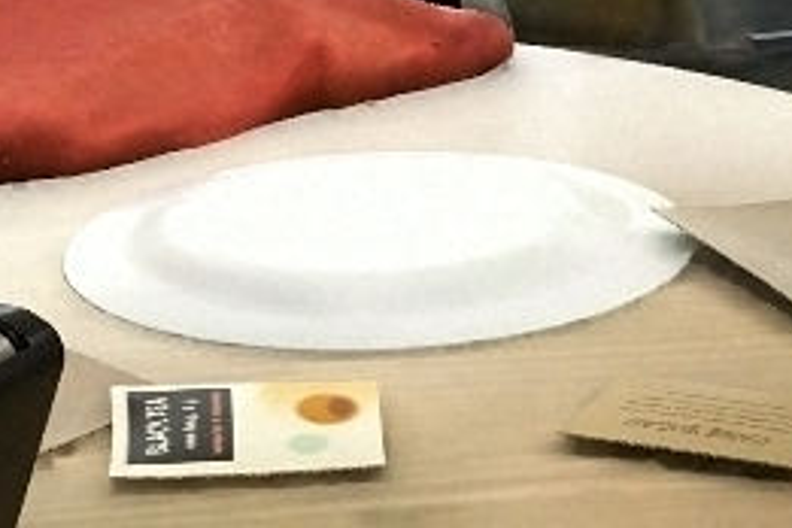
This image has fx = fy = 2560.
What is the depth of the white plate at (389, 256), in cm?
76.7
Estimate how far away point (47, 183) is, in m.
0.871
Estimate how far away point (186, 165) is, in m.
0.881
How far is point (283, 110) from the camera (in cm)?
92.6
